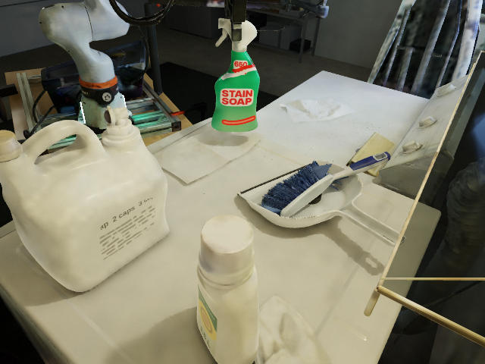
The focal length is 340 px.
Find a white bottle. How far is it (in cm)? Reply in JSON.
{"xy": [233, 336], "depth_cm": 42.0}
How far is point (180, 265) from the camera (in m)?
0.619
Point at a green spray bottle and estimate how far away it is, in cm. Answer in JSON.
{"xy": [244, 76], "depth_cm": 80.3}
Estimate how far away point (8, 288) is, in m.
0.566
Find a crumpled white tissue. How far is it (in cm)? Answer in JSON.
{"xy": [320, 106], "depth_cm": 135.3}
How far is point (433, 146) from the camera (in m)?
0.869
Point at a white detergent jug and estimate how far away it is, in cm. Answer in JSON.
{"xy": [92, 233], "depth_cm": 50.9}
